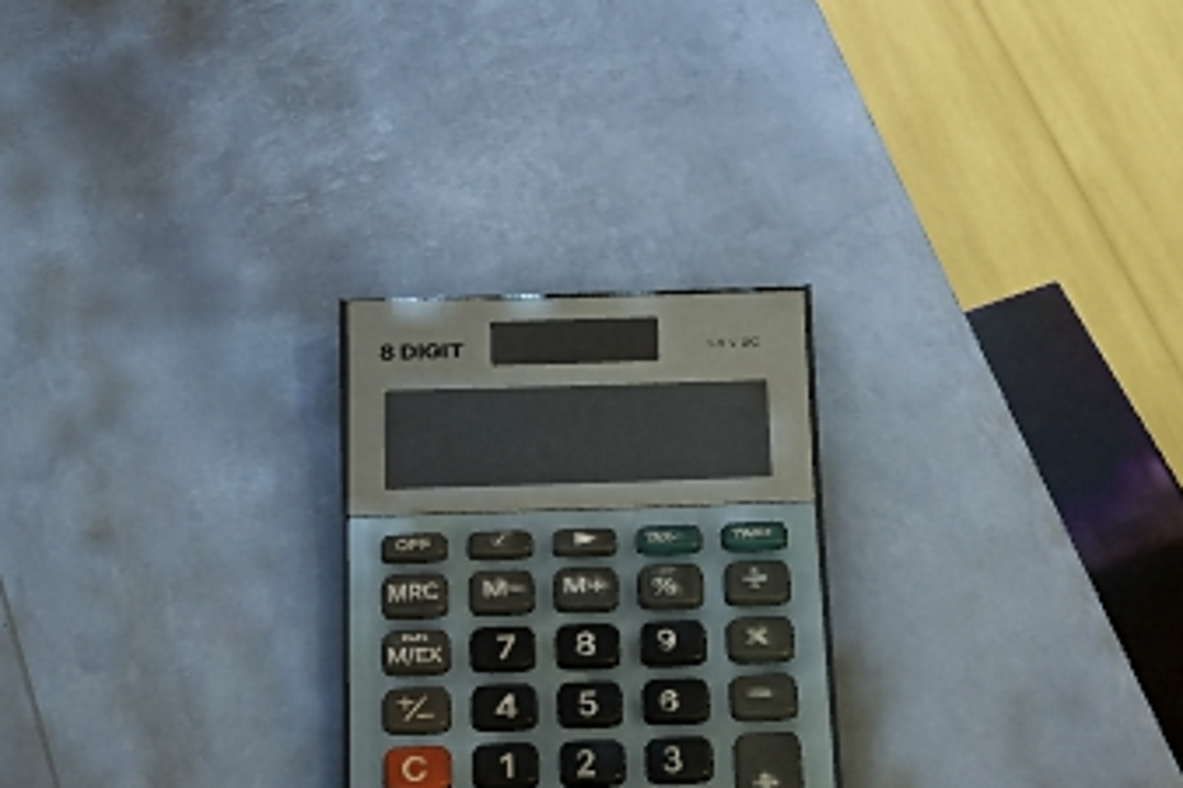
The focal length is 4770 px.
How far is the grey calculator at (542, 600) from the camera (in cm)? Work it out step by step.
True size ~ 10.1 cm
Edges: (343, 606), (829, 592)
Size in pixels = sqrt((829 - 343)**2 + (606 - 592)**2) = 486 px
Distance = focal length * true size / size in pixels = 4770 * 10.1 / 486 = 99.1 cm
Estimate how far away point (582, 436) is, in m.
1.01
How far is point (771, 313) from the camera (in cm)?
102.2
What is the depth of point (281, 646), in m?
1.00
